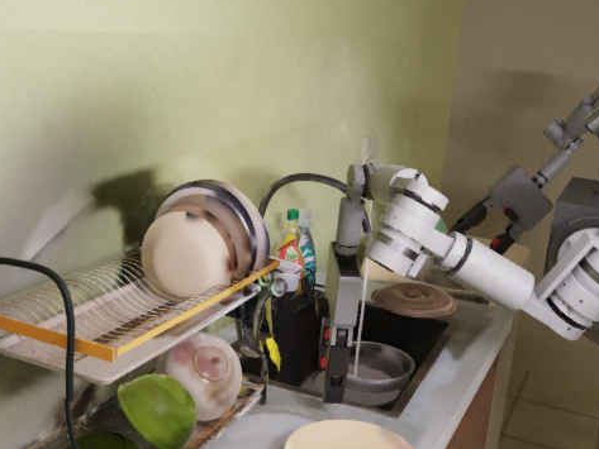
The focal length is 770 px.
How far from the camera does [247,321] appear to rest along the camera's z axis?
2.018 metres

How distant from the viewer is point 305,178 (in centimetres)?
192.3

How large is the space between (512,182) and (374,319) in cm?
57.0

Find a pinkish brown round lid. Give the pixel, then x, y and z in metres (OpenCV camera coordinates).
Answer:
(423, 305), at (0.360, 0.235, 2.215)

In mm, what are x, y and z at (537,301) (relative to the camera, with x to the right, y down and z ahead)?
(384, 125, 1227)

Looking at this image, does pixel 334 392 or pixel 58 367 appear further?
pixel 334 392

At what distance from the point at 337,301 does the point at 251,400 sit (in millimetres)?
312

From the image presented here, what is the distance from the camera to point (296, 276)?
200.3 cm

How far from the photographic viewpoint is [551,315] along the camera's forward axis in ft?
4.011

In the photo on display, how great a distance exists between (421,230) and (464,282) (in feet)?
0.395

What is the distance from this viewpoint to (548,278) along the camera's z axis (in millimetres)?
1234

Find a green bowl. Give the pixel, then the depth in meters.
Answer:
(163, 399), 1.290 meters

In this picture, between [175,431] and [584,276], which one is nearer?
[584,276]

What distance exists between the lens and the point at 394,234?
1.179 m

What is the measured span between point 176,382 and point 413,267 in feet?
1.575

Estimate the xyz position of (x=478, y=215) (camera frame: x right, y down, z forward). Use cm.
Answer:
(52.5, -2.6, 223.9)

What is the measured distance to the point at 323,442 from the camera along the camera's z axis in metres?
1.480

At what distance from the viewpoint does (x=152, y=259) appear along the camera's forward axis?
145.4 centimetres

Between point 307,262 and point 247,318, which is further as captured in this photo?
point 307,262
